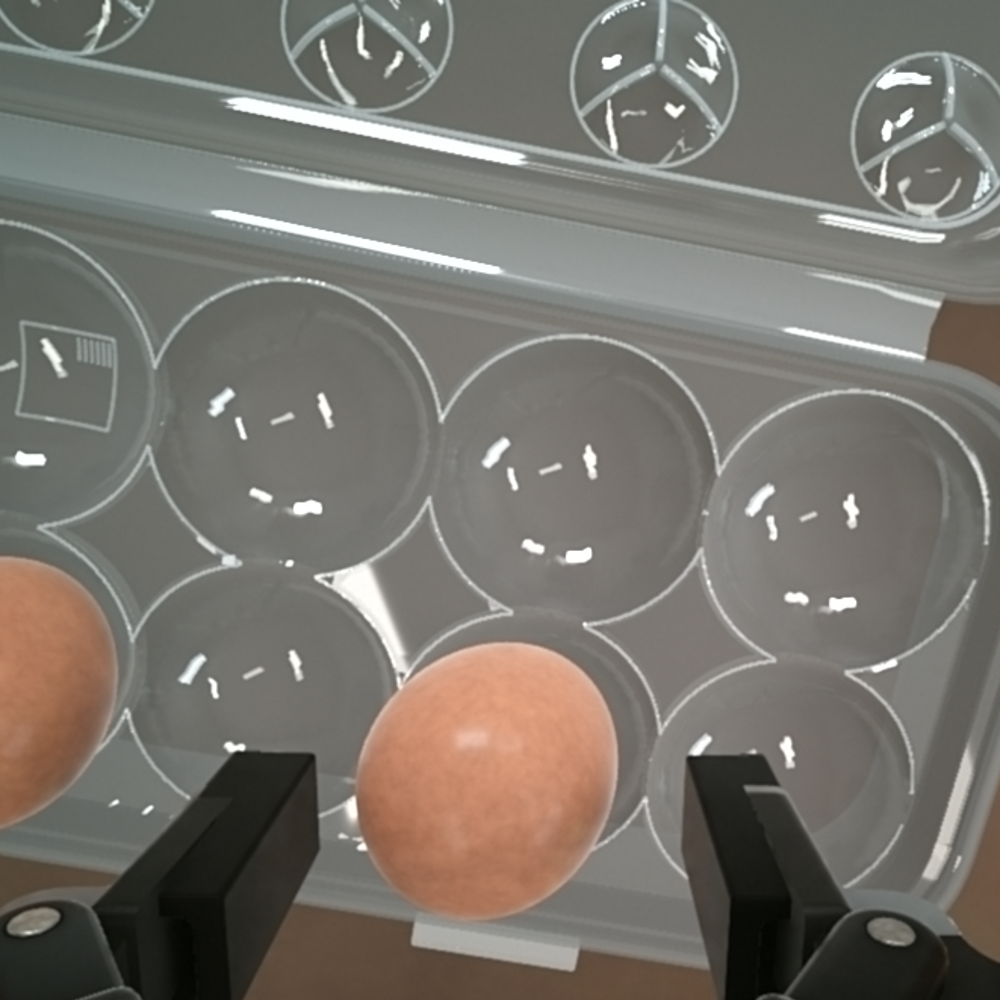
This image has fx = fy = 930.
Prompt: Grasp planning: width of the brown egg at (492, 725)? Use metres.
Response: My estimate is 0.040 meters.

